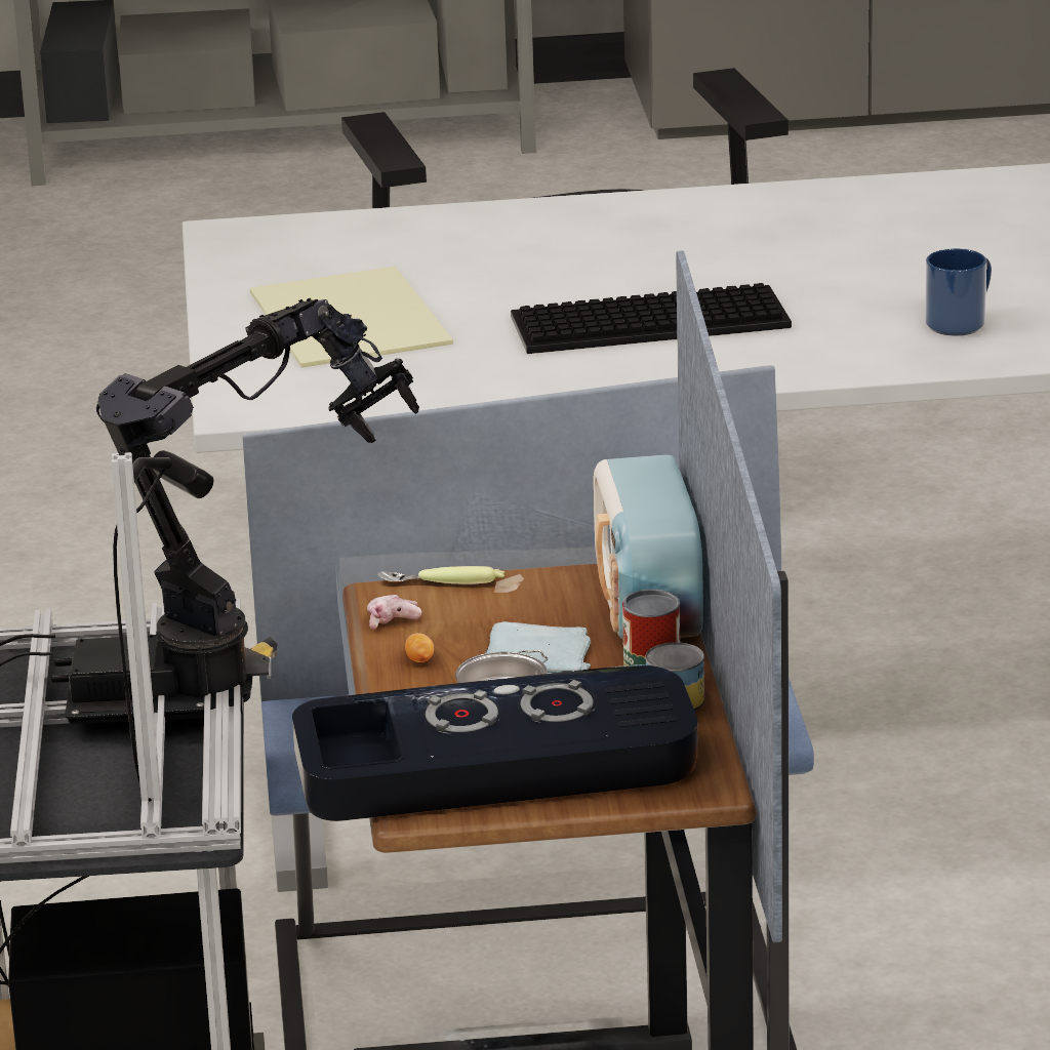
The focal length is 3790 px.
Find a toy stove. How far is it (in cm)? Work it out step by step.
Position in the image: (573, 737)
Edges: (297, 763), (697, 719)
Size in pixels = sqrt((697 - 297)^2 + (763 - 719)^2) = 402 px
Real size: about 43.0 cm
Depth = focal length * real size / size in pixels = 3790 * 43.0 / 402 = 405.4 cm
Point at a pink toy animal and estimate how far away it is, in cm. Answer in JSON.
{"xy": [384, 606], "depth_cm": 438.9}
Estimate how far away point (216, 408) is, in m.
4.90
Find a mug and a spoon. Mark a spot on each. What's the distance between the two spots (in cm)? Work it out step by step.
Mug: pixel (959, 298), depth: about 500.3 cm
Spoon: pixel (457, 572), depth: about 447.7 cm
Gap across the image: about 74.3 cm
Depth gap = 500.3 - 447.7 = 52.6 cm
Straight-line distance = sqrt(gap across the image^2 + depth gap^2) = sqrt(74.3^2 + 52.6^2) = 91.0 cm
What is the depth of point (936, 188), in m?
5.52
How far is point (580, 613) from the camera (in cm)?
441.1
